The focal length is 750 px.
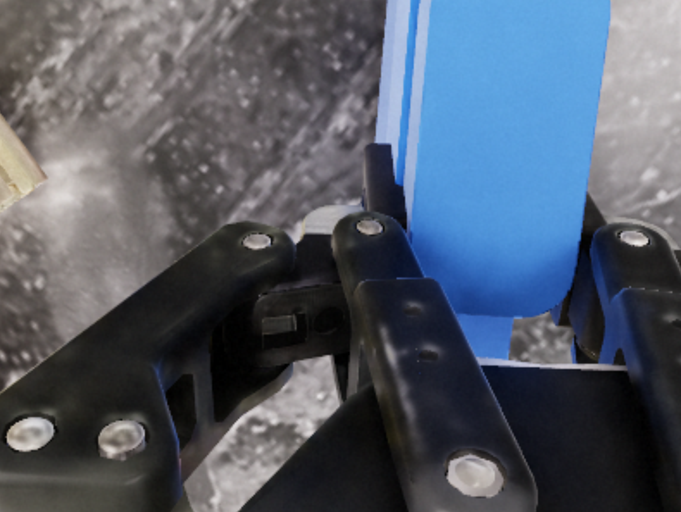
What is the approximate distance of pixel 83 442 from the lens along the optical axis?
8.3 centimetres

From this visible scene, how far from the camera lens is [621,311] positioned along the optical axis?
105mm

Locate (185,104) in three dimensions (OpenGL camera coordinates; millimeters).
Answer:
(-49, 48, -231)

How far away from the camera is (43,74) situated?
228 millimetres

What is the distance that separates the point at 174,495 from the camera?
8.6cm

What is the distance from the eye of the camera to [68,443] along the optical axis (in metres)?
0.083

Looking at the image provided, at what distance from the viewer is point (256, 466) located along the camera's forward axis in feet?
0.890

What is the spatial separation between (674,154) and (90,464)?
20.8 centimetres

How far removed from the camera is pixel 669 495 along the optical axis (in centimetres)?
7.9

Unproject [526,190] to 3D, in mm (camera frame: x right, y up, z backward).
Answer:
(31, 11, -126)

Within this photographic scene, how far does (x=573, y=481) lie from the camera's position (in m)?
0.084

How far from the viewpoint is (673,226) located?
0.242m

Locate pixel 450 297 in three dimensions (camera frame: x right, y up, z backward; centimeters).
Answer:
(1.9, -0.7, -13.2)

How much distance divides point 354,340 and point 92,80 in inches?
6.23
